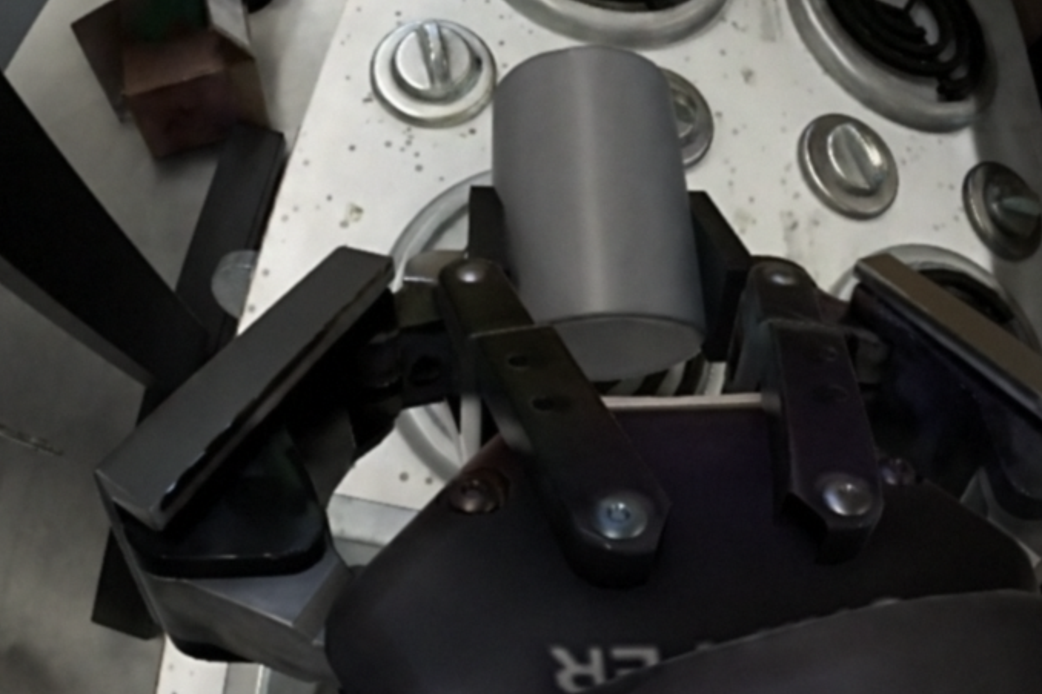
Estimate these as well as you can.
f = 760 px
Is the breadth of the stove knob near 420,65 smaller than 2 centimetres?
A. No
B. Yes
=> A
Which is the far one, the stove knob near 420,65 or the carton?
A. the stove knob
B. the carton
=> B
